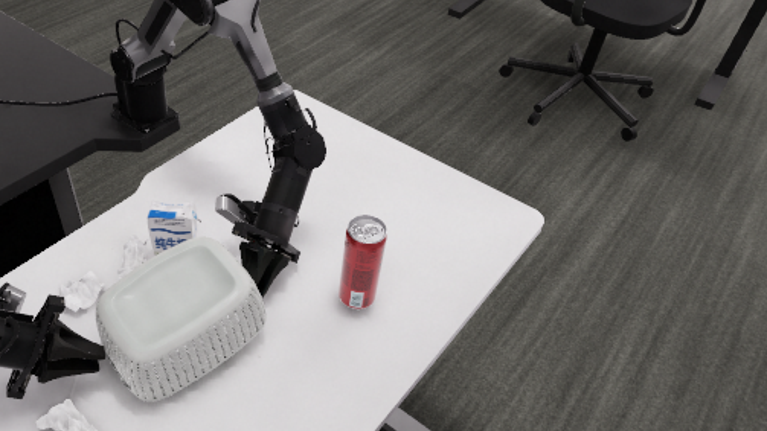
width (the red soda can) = 5.2 cm
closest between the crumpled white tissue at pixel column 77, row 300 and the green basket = the green basket
